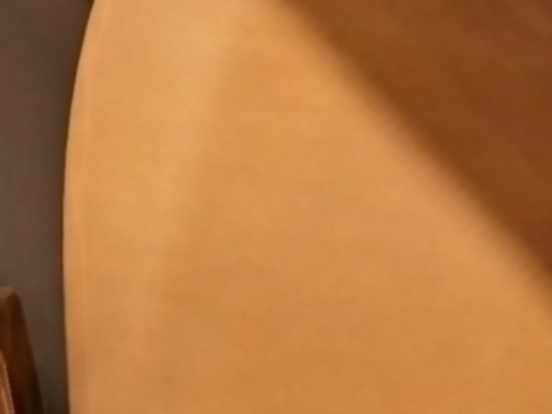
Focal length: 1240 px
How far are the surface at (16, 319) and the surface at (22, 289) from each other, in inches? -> Estimated: 1.8 inches.
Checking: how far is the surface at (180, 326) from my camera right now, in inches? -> Roughly 5.1 inches.
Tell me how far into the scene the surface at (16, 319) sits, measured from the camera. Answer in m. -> 0.139 meters from the camera.
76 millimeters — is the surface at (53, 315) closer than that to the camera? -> no
